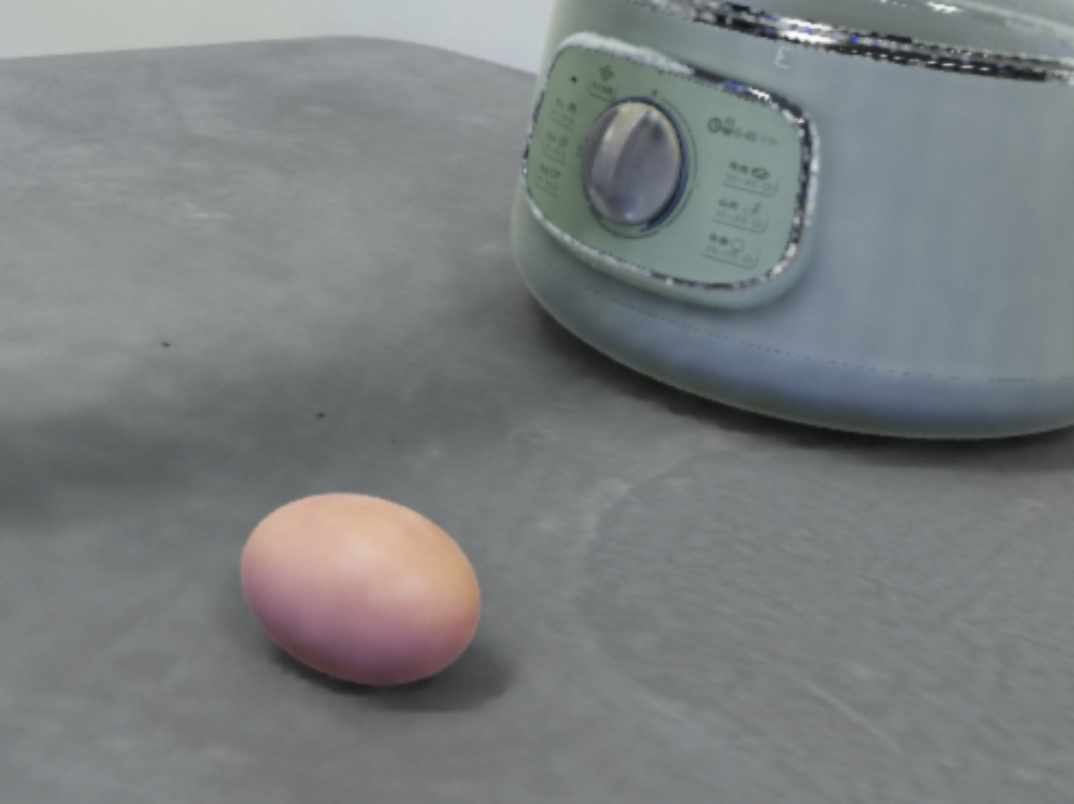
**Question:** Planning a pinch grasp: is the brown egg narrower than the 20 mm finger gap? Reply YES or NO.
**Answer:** NO

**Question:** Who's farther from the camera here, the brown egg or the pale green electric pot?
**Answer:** the pale green electric pot

